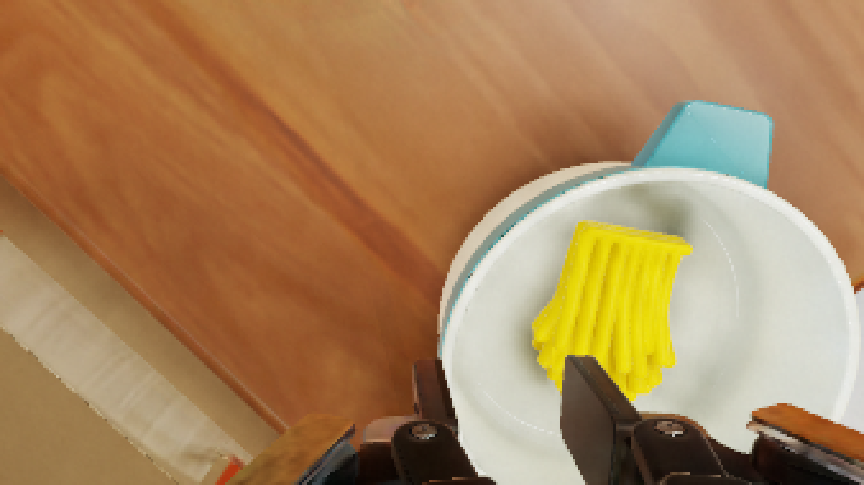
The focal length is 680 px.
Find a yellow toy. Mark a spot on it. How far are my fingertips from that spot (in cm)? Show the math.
Where the fingertips would meet: pixel (502, 392), depth ≈ 16.9 cm
Yellow toy: pixel (594, 284), depth ≈ 23.9 cm
Forward = object depth − fingertip depth = 23.9 − 16.9 = 7.0 cm
Right of the fingertips ≈ 4.9 cm
Down from the fingertips ≈ -2.9 cm
Distance = √(forward² + right² + down²) = √(7.0² + 4.9² + (-2.9)²) = 9.0 cm
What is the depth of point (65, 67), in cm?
25.0
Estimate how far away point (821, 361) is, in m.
0.216
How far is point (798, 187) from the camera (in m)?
0.248
